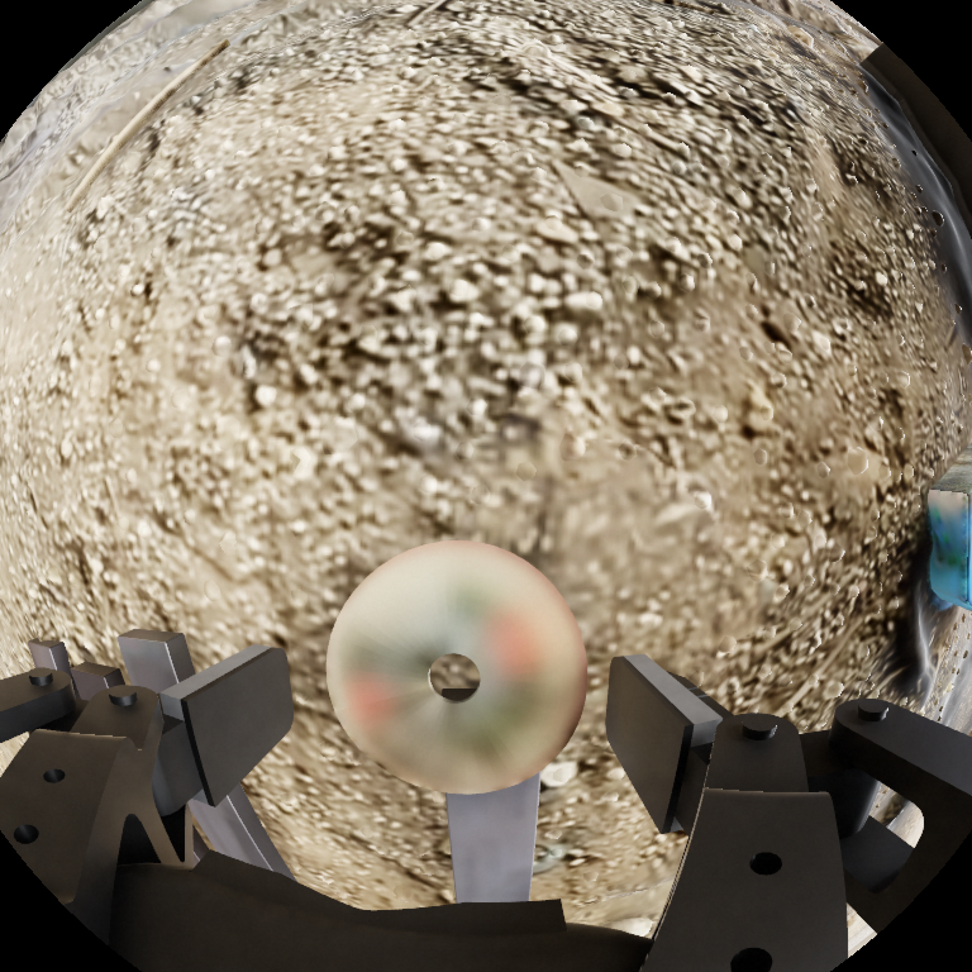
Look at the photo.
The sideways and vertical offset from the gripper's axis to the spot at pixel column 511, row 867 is 0.7 inches right and 2.7 inches down.
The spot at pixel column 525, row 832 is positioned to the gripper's right.
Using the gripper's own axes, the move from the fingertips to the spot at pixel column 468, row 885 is 0.2 inches right, 3.1 inches down and 0.3 inches forward.
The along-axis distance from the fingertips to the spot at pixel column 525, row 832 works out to 0.2 inches.
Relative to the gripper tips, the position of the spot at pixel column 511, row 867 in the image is lower.
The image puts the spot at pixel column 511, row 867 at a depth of 3.4 inches.
